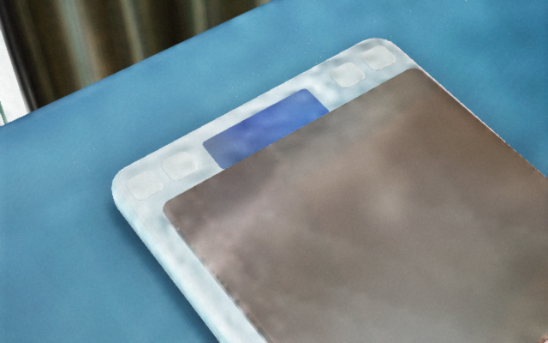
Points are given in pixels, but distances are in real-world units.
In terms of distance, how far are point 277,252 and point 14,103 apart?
2.251 ft

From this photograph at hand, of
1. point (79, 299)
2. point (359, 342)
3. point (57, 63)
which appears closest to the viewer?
point (359, 342)

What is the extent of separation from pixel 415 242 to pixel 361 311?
27 millimetres

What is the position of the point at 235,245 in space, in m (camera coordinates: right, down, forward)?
(-0.011, 0.020, 0.304)

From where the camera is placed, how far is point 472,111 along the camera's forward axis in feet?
1.161

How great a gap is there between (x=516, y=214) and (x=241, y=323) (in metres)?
0.081

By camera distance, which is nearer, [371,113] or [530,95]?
[371,113]

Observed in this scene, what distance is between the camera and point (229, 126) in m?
0.340

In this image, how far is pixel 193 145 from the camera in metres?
0.336

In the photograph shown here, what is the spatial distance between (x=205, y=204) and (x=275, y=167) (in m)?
0.023

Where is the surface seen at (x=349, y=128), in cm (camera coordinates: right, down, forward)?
(2.2, -1.3, 32.9)

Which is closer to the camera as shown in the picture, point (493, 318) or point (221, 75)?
point (493, 318)

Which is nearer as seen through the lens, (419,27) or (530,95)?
(530,95)

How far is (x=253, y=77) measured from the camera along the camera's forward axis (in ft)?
1.210

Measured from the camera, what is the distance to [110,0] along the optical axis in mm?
796

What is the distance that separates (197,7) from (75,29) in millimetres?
125

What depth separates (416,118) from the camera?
1.081 ft

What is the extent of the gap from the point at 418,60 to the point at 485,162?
6.4 cm

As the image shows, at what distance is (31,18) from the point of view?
0.853 meters

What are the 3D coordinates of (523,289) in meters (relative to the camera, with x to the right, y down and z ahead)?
(0.065, 0.031, 0.289)

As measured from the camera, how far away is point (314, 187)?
315 mm

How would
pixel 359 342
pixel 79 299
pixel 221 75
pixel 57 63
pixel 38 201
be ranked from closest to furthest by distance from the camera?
pixel 359 342
pixel 79 299
pixel 38 201
pixel 221 75
pixel 57 63

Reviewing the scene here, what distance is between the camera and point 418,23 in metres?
0.381
